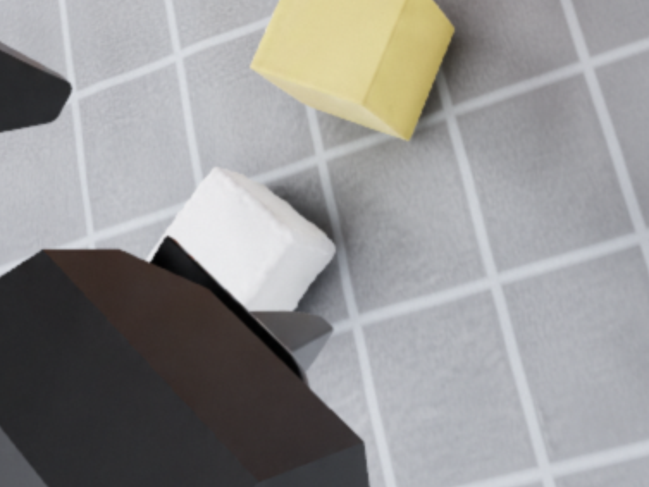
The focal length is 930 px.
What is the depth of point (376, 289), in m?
0.246
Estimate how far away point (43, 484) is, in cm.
7.8
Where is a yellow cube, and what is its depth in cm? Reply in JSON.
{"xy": [379, 57], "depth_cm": 22.4}
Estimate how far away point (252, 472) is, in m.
0.080
